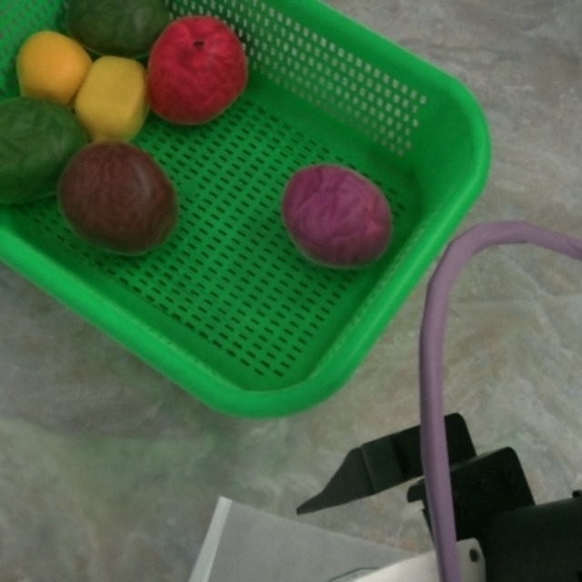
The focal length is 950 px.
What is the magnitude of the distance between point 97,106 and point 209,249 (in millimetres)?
130

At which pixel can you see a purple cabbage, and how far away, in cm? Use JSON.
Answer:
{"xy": [338, 197], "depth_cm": 61.2}

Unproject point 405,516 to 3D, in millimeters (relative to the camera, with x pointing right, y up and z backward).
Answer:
(74, -146, -618)

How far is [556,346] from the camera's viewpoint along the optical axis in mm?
655

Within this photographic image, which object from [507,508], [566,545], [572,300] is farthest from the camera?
[572,300]

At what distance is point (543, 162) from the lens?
70.4 centimetres

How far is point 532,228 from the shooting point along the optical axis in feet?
0.803

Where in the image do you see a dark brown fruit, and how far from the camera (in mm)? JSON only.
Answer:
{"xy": [101, 208], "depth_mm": 623}

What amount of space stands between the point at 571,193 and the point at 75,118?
1.192ft

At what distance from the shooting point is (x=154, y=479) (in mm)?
632

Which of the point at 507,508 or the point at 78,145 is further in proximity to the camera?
the point at 78,145

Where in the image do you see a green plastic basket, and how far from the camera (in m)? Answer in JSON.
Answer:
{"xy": [346, 333], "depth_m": 0.593}

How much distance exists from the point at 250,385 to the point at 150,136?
8.18 inches

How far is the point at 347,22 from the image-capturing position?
629 mm

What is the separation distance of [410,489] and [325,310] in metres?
0.306

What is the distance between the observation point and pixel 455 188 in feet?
1.932

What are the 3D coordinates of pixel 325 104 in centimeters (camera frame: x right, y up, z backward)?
(2.6, 14.3, -72.6)

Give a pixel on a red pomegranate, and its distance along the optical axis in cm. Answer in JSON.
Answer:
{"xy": [177, 88], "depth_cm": 67.1}

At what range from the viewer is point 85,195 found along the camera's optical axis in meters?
0.622

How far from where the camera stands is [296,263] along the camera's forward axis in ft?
2.216

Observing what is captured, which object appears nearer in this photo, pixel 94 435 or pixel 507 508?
pixel 507 508
